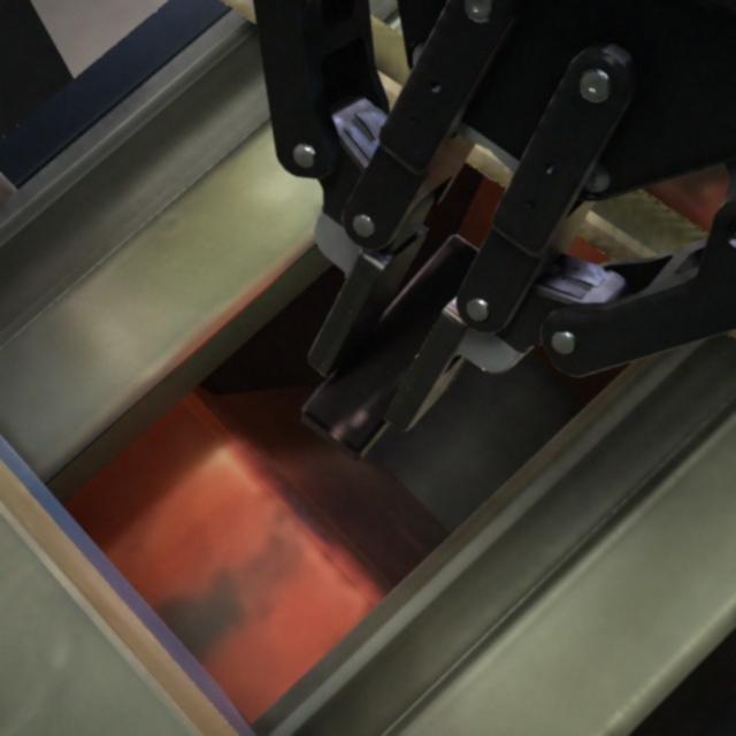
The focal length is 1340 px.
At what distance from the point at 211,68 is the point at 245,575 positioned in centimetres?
18.1

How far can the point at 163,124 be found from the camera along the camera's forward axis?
0.443 metres

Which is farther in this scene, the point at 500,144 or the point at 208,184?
the point at 208,184

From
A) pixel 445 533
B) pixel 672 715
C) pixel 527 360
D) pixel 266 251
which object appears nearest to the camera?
pixel 266 251

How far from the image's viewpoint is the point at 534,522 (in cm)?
40.4

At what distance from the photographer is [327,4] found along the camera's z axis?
0.279m

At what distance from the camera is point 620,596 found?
1.328 ft

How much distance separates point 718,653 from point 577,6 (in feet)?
1.657

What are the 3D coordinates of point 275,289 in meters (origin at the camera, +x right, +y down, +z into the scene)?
(-0.031, -0.026, 0.444)

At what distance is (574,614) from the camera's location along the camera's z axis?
1.326 ft

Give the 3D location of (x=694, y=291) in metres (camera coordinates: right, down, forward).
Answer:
(0.060, -0.014, 0.245)

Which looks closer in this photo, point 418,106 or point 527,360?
point 418,106

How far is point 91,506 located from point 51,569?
0.180 m

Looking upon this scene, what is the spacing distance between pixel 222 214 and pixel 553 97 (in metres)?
0.224

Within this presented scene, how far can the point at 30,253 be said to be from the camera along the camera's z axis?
0.435 m

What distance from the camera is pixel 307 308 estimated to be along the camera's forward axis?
563mm

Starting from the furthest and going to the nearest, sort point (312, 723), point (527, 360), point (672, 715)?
point (527, 360) → point (672, 715) → point (312, 723)

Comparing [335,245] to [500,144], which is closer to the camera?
[500,144]

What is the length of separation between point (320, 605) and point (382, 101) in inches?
9.58

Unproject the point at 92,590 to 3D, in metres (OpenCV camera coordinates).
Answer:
(-0.069, 0.056, 0.337)

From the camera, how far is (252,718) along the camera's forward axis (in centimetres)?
47.4

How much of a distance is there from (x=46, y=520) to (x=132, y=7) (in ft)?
3.636

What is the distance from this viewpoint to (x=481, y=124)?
254mm
